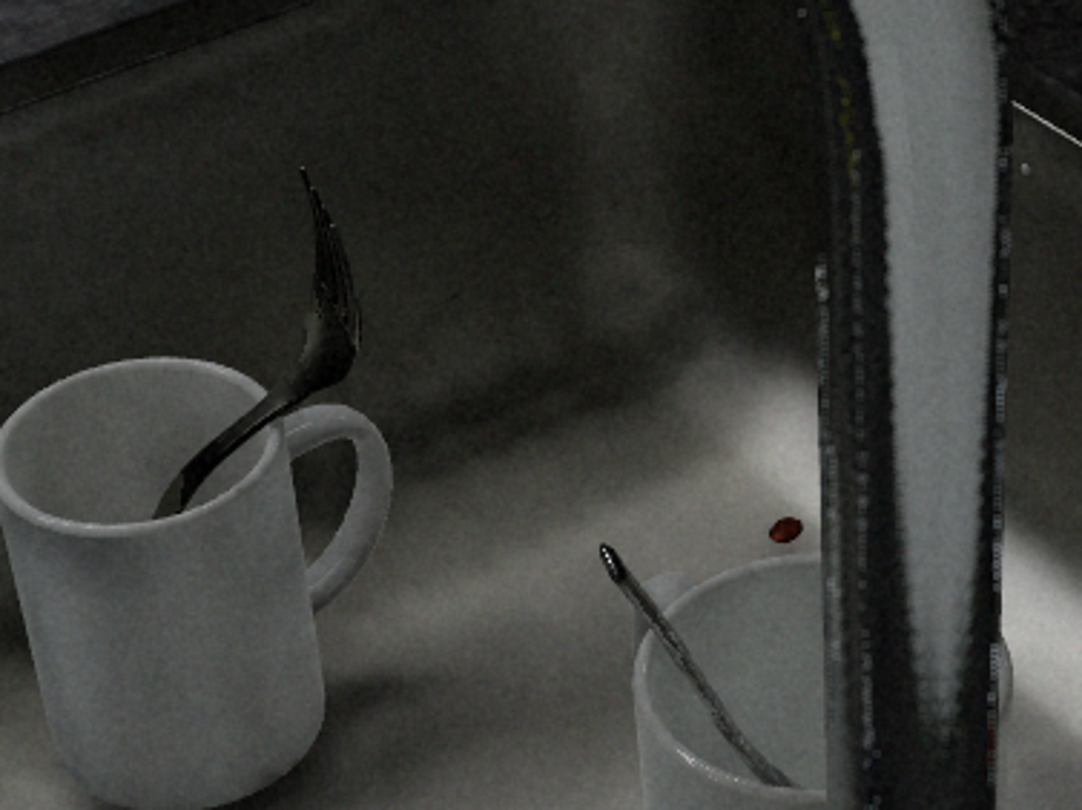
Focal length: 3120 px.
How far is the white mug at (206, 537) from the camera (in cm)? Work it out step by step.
True size ≈ 10.6 cm
Opposite edges: (163, 356), (265, 786)
Size in the image = sqrt((265 - 163)^2 + (786 - 356)^2) = 442 px
Depth = focal length * true size / size in the image = 3120 * 10.6 / 442 = 74.8 cm
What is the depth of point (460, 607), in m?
0.809
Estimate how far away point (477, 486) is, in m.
0.846
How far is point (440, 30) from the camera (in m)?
0.817
